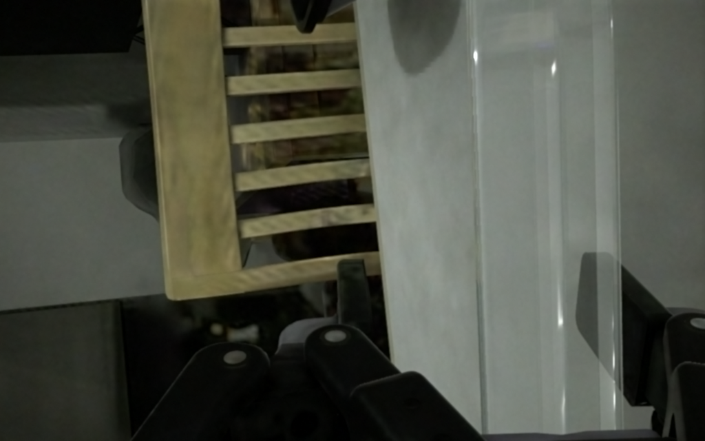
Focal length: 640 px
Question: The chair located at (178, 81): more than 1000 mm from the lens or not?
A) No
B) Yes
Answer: A

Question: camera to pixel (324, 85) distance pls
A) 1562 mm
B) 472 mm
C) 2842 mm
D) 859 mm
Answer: D

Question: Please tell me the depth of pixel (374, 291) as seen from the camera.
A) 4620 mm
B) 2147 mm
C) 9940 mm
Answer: B

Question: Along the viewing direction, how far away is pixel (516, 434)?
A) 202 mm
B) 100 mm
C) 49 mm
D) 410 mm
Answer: B

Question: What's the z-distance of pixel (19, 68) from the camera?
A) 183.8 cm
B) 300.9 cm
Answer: A

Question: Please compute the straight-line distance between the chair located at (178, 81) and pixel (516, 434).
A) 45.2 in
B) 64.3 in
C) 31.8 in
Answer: C

